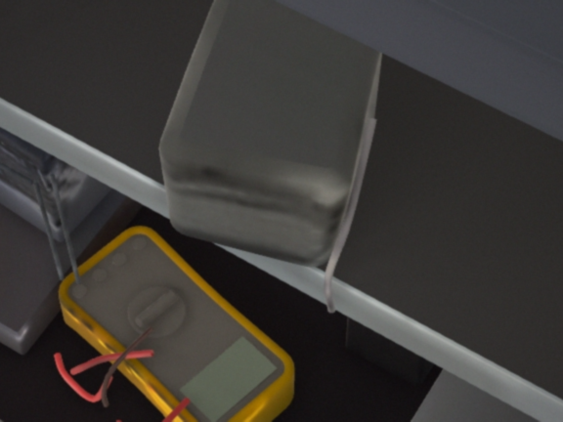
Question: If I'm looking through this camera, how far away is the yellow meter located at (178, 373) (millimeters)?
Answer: 1077 mm

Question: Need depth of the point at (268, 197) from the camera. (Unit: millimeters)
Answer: 866 mm

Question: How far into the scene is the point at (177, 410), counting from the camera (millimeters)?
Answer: 1043 mm

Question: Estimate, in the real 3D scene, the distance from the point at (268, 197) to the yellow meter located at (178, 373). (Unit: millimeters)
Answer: 248 mm

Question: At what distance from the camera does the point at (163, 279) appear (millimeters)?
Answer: 1116 mm

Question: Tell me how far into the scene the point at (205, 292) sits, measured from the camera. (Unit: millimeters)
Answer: 1110 mm

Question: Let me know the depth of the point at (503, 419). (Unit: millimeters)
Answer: 1004 mm

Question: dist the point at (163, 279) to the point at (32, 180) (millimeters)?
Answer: 116 mm

